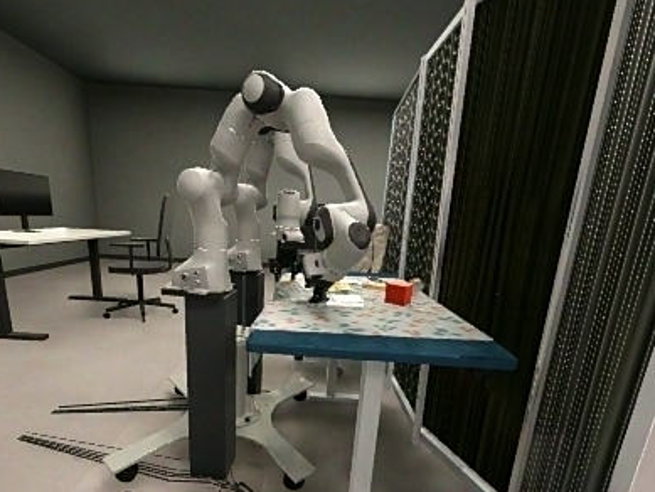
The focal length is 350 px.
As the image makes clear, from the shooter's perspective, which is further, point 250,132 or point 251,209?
point 251,209

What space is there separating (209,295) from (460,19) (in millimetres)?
1373

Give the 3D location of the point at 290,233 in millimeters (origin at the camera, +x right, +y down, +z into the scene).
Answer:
(-143, -32, 1245)

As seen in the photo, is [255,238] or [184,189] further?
[255,238]

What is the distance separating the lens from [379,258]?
223.5 centimetres

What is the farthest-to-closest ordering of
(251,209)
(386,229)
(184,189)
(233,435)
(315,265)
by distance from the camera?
1. (386,229)
2. (251,209)
3. (233,435)
4. (184,189)
5. (315,265)

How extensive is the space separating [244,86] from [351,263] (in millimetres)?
543

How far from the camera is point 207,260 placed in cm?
111.9

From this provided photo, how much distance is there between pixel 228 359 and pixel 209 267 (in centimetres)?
33.8

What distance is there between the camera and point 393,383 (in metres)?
1.911

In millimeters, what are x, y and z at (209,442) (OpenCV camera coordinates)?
(-446, 729, 1148)

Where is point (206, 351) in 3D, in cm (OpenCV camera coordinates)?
(-42.9, 36.8, 112.4)

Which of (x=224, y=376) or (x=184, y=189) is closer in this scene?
(x=184, y=189)

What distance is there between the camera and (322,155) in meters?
0.976

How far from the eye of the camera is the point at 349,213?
3.081 feet

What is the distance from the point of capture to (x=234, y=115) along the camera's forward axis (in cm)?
106.7

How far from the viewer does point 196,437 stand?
1147mm

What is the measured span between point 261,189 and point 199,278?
657mm

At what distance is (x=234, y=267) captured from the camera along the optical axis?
161.8cm

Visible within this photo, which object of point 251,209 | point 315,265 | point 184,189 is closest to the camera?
point 315,265

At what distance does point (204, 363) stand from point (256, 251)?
64.1cm

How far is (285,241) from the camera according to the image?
1.226m

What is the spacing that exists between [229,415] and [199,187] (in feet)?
2.686
